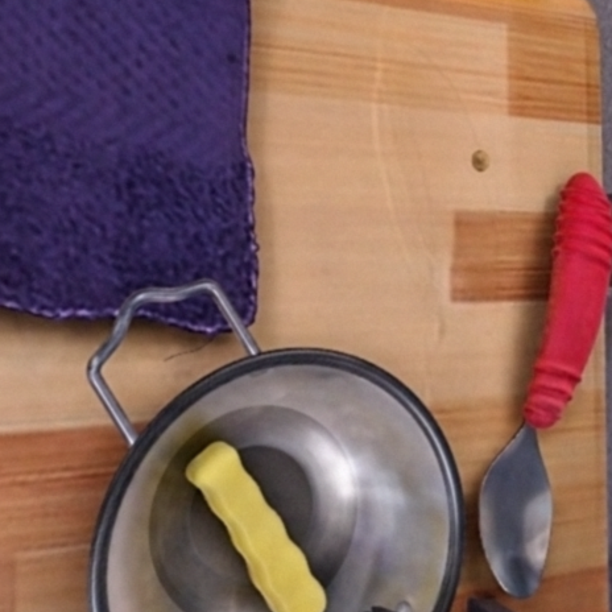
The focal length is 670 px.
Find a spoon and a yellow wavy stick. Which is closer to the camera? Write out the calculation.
Spoon: at (582, 282), depth ≈ 21.2 cm
Yellow wavy stick: at (263, 555), depth ≈ 17.3 cm
Comparison: 17.3 < 21.2
Closer to the camera: yellow wavy stick
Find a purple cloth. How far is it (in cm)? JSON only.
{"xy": [111, 160], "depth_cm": 16.6}
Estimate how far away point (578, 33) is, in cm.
23.5
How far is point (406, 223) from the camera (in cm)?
20.9
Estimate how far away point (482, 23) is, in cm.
22.0
